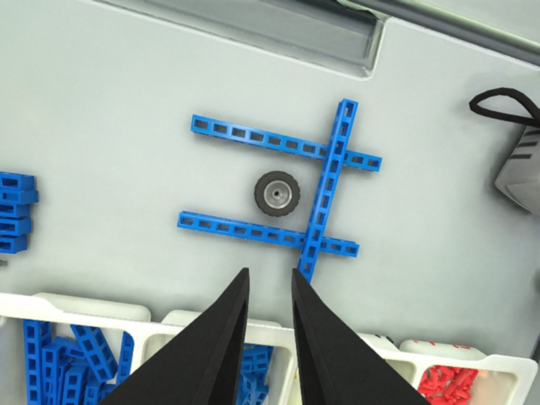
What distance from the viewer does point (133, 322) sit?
0.115m

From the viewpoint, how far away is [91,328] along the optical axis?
0.444 ft

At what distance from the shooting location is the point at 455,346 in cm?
17.0

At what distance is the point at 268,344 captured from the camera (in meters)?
0.126

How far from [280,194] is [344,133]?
0.186 ft

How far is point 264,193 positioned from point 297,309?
67 millimetres

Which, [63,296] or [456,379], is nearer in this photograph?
[63,296]

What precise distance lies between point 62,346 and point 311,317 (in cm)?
17.7

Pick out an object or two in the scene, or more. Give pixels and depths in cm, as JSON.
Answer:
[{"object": "blue brick", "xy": [259, 353], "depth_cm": 14.6}]

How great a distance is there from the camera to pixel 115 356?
144 mm

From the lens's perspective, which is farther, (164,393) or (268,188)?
(268,188)

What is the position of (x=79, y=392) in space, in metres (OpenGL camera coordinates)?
(-0.129, -0.129, -0.134)

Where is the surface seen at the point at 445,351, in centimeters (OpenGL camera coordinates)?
(14.2, -12.1, -16.0)

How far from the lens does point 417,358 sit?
0.458ft

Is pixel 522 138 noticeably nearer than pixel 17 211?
No

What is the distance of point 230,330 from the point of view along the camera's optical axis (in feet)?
0.217

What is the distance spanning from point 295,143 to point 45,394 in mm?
239

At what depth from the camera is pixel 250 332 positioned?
0.123 meters
